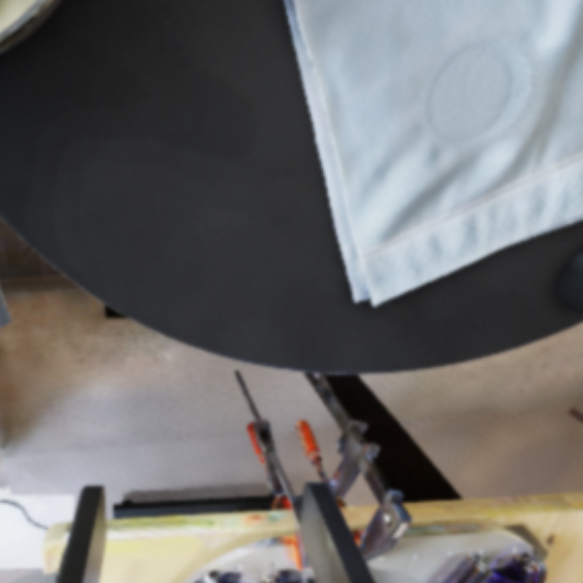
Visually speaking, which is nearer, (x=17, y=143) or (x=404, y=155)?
(x=17, y=143)

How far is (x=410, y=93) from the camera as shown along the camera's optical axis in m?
0.421

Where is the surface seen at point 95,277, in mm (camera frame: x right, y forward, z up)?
(-203, 375, 16)

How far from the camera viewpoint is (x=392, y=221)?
1.500 ft

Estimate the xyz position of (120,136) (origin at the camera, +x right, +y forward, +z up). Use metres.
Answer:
(-0.158, 0.339, 0.140)

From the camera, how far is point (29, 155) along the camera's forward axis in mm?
313

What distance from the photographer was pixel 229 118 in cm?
37.1

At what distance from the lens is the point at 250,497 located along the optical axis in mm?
1569

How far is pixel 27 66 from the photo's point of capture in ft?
0.953

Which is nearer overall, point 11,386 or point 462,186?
point 462,186

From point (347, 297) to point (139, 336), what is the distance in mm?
904

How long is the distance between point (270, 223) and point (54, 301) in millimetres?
934

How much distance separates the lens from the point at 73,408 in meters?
1.209

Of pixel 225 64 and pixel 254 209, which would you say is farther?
pixel 254 209

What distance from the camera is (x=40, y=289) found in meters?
1.030

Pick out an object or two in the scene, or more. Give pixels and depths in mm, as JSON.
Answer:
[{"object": "light blue towel", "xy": [497, 120], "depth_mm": 465}]

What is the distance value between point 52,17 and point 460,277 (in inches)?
18.88

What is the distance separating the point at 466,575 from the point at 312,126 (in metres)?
0.517
